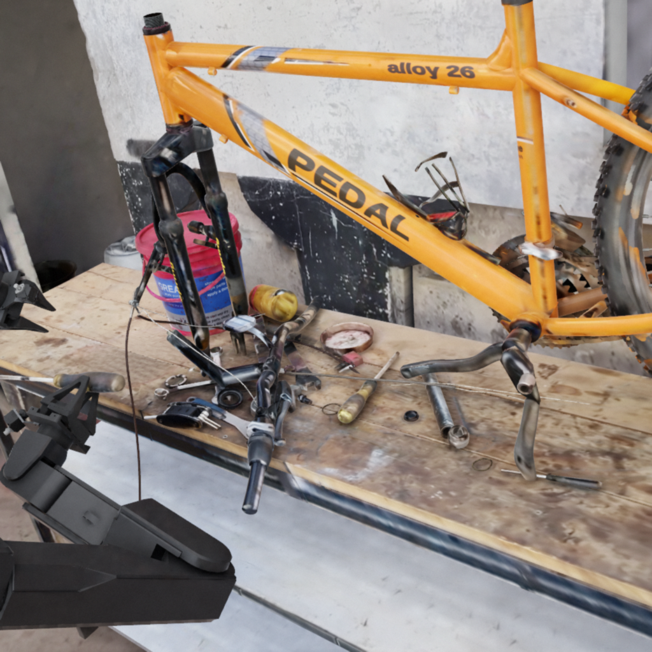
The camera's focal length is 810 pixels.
**Question:** farther from camera: the bicycle handlebar at x=260, y=444 than the shallow round container at x=336, y=343?
[1] Yes
[2] No
**Answer:** [2]

**Question:** farther from camera: the spot at x=471, y=224 than the black suspension fork at x=162, y=160?
[1] No
[2] Yes
**Answer:** [2]

**Question:** farther from camera: the spot at x=187, y=566 than the screwdriver at x=102, y=385?
[1] No
[2] Yes
**Answer:** [1]

**Question:** farther from camera: the spot at x=612, y=25 than the spot at x=325, y=552?
[1] No
[2] Yes
**Answer:** [1]

**Question:** Please tell me the depth of the metal pipe at x=460, y=439 as seen from the camera.
[1] 1.19 m
[2] 1.80 m
**Answer:** [1]

